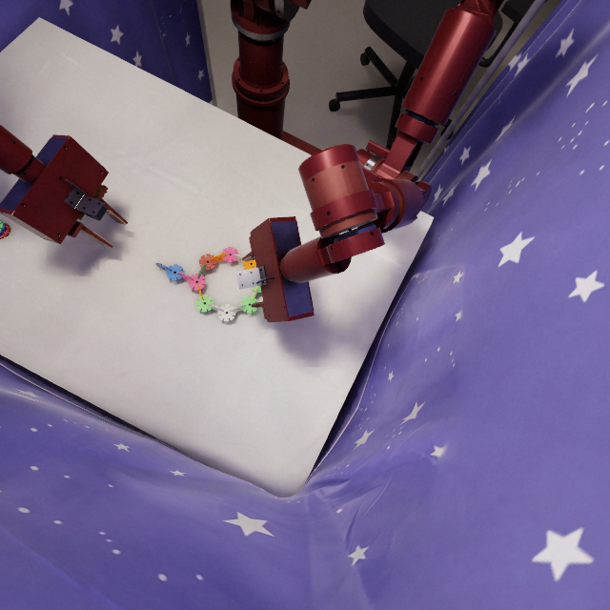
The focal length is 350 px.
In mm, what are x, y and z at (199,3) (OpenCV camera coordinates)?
(-374, -1071, 1227)

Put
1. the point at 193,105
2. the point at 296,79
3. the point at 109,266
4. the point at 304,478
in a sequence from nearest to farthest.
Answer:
1. the point at 304,478
2. the point at 109,266
3. the point at 193,105
4. the point at 296,79

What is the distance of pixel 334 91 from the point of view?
1.775m

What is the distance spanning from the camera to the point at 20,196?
476 mm

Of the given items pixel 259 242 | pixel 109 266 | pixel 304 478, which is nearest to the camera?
pixel 259 242

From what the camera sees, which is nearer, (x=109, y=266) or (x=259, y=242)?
(x=259, y=242)

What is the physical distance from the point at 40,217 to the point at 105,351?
0.241 meters

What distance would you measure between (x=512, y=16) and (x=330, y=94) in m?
0.880

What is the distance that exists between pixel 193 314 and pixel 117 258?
7.15 inches

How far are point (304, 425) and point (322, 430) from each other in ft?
0.111

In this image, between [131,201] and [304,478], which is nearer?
[304,478]

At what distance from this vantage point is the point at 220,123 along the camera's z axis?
0.770 metres

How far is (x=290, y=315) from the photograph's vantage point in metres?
0.469

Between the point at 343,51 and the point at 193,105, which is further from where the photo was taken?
the point at 343,51

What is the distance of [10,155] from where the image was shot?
44.8 centimetres

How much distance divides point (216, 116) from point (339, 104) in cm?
114.6

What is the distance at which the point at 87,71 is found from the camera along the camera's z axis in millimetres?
763

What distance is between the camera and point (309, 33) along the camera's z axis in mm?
1857

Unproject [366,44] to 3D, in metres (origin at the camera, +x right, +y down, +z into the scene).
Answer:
(0.336, -1.424, 1.888)

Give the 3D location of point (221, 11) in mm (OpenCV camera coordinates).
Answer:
(-440, -1546, 1823)

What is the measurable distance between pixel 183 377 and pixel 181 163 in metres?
0.447

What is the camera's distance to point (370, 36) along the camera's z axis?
190.6 centimetres

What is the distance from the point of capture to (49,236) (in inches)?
20.14
